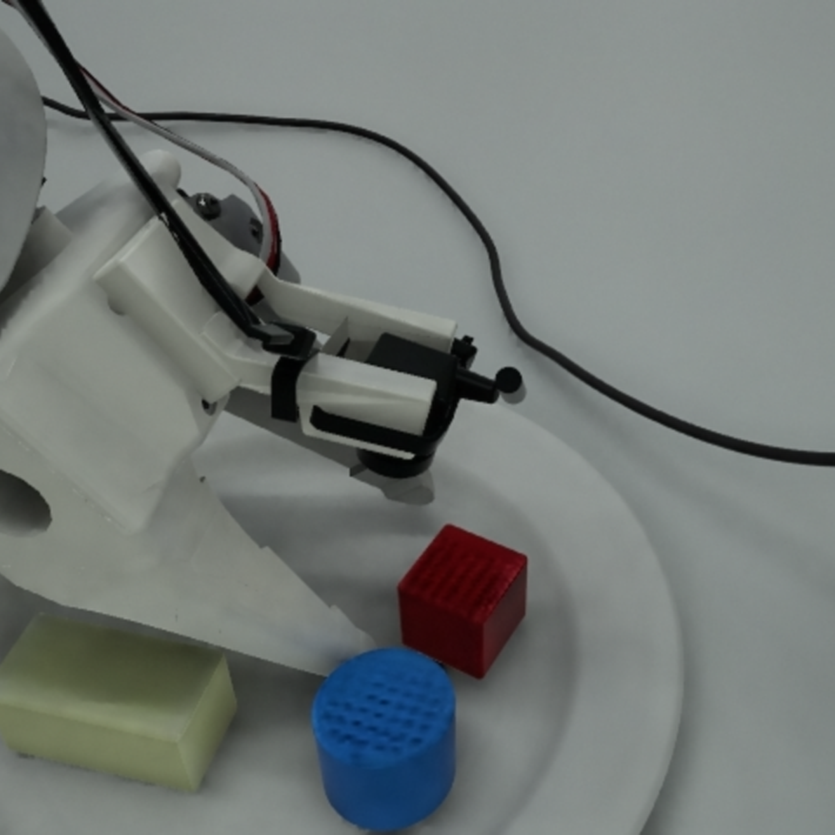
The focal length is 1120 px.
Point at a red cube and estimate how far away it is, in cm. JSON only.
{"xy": [460, 566], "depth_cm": 23.0}
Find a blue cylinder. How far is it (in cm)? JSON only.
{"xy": [371, 761], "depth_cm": 19.4}
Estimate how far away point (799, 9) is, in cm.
51.2
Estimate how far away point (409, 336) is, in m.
0.185
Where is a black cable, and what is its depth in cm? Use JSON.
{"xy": [827, 460], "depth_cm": 22.7}
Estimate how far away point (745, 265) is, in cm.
35.5
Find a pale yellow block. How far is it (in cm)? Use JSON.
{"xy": [166, 688], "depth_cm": 20.8}
